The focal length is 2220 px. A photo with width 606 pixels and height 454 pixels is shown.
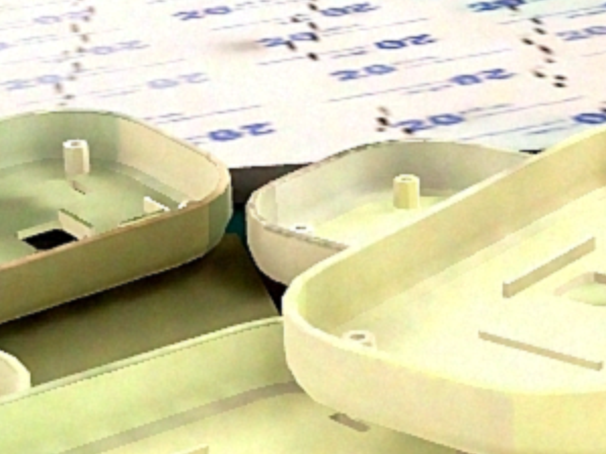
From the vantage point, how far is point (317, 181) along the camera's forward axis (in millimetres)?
385

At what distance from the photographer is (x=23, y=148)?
1.302 ft

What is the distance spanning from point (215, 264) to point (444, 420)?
0.120m

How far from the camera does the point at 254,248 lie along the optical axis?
36.2 cm

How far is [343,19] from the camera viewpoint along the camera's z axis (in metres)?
0.491

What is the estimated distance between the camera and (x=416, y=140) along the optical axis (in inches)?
15.59

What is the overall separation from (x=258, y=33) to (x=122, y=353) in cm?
16.1

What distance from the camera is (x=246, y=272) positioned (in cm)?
36.4

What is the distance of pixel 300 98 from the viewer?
0.437m

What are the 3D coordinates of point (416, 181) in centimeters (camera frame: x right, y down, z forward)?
(2.0, -0.8, 38.9)

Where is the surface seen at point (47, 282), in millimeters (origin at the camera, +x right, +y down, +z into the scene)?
(-39, 9, 341)

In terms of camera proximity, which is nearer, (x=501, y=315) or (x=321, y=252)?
(x=501, y=315)

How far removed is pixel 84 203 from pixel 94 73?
0.080 meters

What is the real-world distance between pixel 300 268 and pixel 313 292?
71mm

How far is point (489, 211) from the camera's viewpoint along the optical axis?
31.1 cm

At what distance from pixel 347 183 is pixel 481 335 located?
0.112m

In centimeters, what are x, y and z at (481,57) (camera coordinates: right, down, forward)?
(3.7, -3.5, 45.9)

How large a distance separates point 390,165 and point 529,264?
93 millimetres

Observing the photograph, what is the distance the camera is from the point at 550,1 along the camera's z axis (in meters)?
0.499
